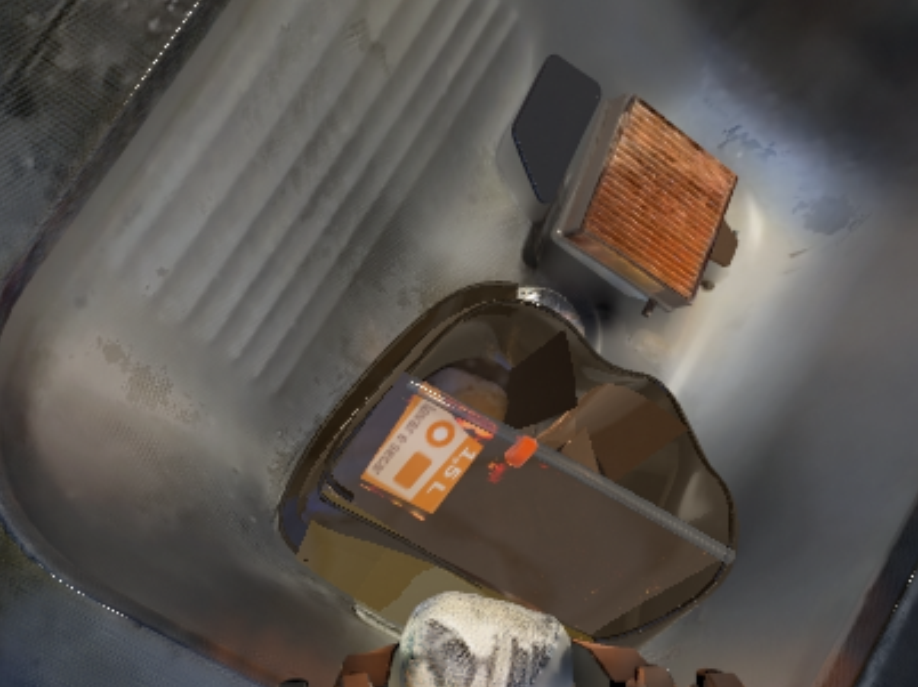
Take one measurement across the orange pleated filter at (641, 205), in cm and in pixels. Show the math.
True span ≈ 17.0 cm
Edge pixels: (520, 106), (708, 260)
Apparent span = √((708 − 520)² + (260 − 106)²) = 243 px
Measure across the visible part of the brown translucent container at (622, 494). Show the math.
True span ≈ 23.9 cm
Edge pixels: (349, 389), (682, 616)
Apparent span = √((682 − 349)² + (616 − 389)²) = 403 px
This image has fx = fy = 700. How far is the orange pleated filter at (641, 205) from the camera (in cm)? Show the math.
Depth = focal length × true span ÷ apparent span = 700 × 17.0 ÷ 243 = 49.0 cm
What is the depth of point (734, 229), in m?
0.557
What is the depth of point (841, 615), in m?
0.352
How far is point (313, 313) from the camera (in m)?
0.427
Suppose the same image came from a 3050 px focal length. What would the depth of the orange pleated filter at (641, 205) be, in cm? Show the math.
Depth = focal length × true span ÷ apparent span = 3050 × 17.0 ÷ 243 = 213.4 cm
